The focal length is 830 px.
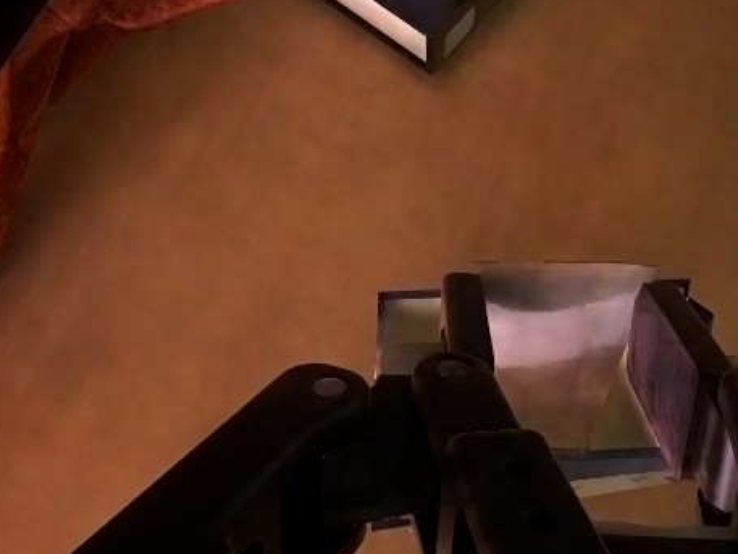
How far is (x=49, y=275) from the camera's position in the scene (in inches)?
12.95

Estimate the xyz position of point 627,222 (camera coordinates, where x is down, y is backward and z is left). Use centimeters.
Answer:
(-2.1, -31.8, -10.0)

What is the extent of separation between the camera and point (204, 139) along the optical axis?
13.41 inches

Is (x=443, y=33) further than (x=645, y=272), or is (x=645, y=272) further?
(x=443, y=33)

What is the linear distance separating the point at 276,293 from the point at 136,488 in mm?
85

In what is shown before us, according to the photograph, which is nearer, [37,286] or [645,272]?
[645,272]

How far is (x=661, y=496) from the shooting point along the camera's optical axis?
0.289 meters

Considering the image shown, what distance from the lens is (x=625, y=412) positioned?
0.239 metres

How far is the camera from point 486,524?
8.8 centimetres

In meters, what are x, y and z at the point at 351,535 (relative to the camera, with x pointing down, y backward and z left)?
(0.038, -0.125, 0.003)

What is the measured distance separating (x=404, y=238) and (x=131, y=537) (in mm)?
239

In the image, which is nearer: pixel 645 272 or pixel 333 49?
pixel 645 272

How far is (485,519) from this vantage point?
0.291ft

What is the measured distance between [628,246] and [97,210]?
0.209 metres

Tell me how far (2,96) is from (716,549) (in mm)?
242

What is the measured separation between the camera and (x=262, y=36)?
35.3 centimetres

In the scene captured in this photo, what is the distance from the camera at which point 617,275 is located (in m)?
0.161
